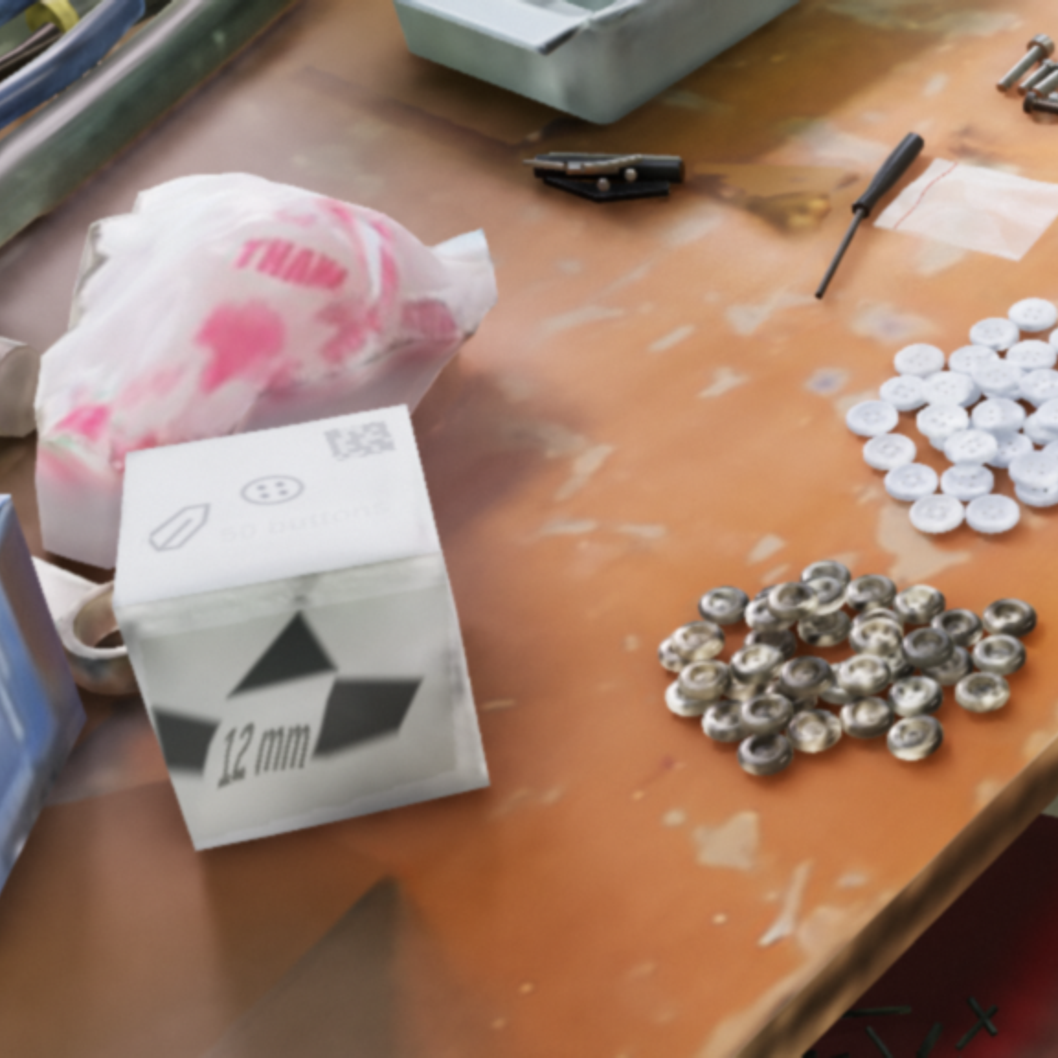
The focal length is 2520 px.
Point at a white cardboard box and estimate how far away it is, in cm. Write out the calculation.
Position in the image: (298, 553)
Opposite edges: (246, 433), (330, 822)
Size in pixels = sqrt((330 - 246)^2 + (822 - 433)^2) = 398 px
True size ≈ 9.5 cm
Distance = focal length * true size / size in pixels = 2520 * 9.5 / 398 = 60.2 cm
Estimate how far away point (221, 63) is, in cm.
87.6
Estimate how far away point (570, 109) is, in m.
0.85
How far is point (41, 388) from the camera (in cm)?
67.2
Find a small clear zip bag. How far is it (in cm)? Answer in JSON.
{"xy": [1024, 208], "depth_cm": 77.7}
